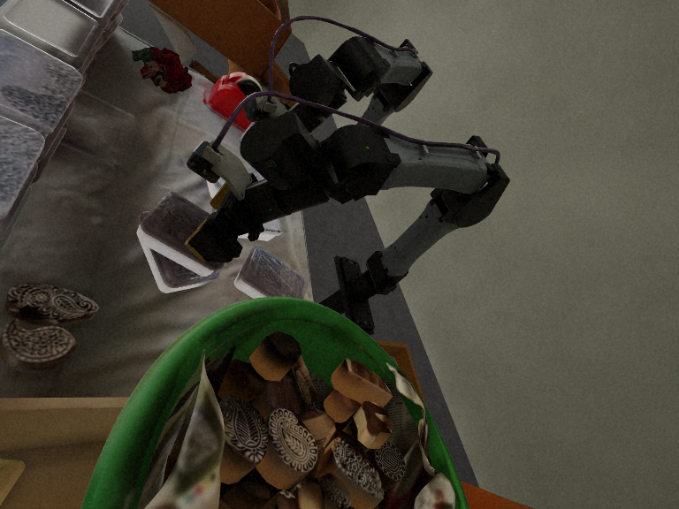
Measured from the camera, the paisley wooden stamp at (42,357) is 13.7 inches away.
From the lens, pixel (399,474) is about 15.3 inches away.
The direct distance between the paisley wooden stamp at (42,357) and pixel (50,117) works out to 10.8 inches.
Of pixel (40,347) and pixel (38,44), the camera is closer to pixel (40,347).
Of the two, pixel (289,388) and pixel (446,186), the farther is pixel (446,186).
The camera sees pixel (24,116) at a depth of 14.2 inches.
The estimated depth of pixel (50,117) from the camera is 15.1 inches.
